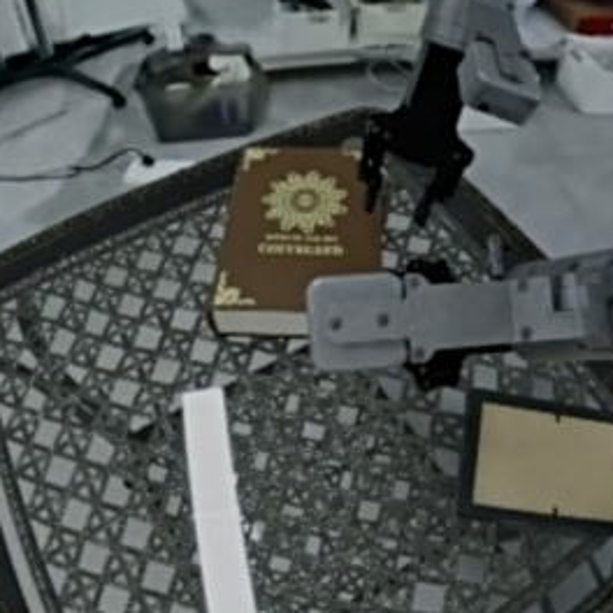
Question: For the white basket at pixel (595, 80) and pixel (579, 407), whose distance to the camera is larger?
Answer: I'd go with the white basket at pixel (595, 80).

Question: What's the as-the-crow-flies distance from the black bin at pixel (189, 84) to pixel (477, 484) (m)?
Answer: roughly 1.50 metres

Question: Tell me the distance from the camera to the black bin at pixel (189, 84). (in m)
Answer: That's 1.55 metres.

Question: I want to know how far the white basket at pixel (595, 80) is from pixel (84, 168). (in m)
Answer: Best guess: 1.83 metres.

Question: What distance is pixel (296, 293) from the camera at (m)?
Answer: Approximately 0.46 metres.

